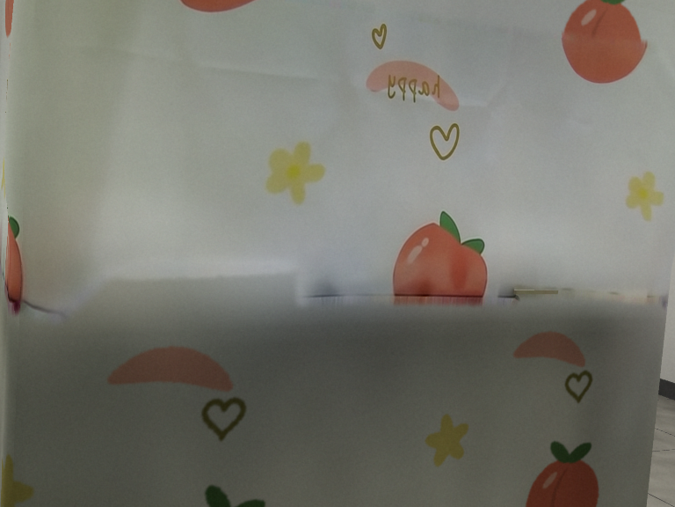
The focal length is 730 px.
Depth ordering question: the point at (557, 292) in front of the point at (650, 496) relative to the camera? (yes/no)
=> yes
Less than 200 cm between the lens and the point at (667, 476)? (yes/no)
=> no
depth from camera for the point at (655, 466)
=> From the lens, the point at (655, 466) is about 257 cm away.
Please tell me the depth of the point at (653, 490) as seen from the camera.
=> The depth of the point at (653, 490) is 235 cm.
